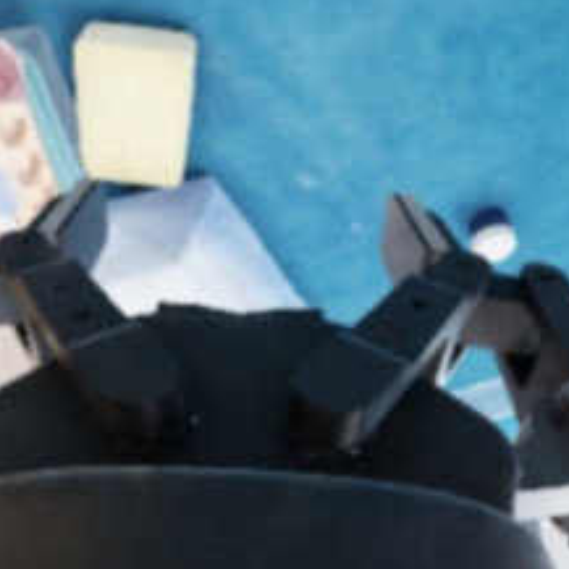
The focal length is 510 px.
the yellow sponge near 145,98 camera distance: 0.28 meters
proximity winner the surface at 268,48 vs the surface at 557,410: The surface at 557,410
closer to viewer the surface at 182,30 vs the surface at 150,441: The surface at 150,441
the surface at 418,11 observed depth: 0.26 meters
camera-nearest of the surface at 449,166 and the surface at 103,350: The surface at 103,350
